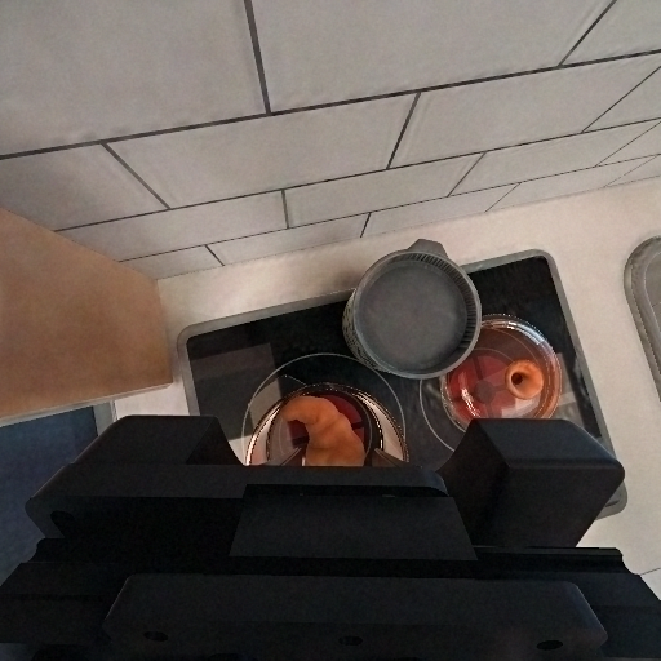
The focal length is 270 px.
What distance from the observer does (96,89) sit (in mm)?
65

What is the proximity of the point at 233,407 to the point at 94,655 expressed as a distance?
15.1 centimetres

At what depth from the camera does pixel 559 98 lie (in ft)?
0.345

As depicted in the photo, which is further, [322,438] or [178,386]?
[178,386]

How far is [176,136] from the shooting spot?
3.25 inches

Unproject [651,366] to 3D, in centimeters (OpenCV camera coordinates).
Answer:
(23.9, 2.6, 20.0)

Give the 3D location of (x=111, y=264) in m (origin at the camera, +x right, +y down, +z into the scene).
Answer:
(-0.116, -0.035, 0.142)

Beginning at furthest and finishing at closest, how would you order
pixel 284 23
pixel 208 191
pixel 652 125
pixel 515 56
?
pixel 652 125, pixel 208 191, pixel 515 56, pixel 284 23

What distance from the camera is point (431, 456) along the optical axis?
181 mm

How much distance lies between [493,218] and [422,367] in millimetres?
144

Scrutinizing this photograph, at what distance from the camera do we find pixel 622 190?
0.698 feet

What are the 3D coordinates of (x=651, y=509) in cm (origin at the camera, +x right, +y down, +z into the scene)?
(22.9, 12.8, 19.2)

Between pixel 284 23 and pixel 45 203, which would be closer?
pixel 284 23

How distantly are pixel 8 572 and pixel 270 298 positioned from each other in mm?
312

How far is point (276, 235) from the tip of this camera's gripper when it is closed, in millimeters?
134

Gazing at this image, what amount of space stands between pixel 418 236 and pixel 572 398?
0.159 meters

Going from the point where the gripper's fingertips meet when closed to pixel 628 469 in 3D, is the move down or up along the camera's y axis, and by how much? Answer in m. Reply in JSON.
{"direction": "down", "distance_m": 0.029}

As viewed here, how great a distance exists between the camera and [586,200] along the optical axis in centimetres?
21.0

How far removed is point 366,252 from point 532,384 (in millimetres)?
138

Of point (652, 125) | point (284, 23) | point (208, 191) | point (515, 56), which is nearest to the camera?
point (284, 23)

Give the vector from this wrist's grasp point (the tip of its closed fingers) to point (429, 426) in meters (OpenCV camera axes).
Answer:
(0.064, -0.005, 0.030)

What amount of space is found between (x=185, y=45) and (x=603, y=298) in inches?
11.13

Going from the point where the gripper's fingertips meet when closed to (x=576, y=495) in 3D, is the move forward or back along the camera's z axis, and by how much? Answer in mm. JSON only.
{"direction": "back", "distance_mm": 108}

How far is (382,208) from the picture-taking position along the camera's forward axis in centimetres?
16.0

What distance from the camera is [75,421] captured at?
300 millimetres

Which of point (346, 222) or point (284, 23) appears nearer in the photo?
point (284, 23)

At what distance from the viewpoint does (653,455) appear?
0.640ft
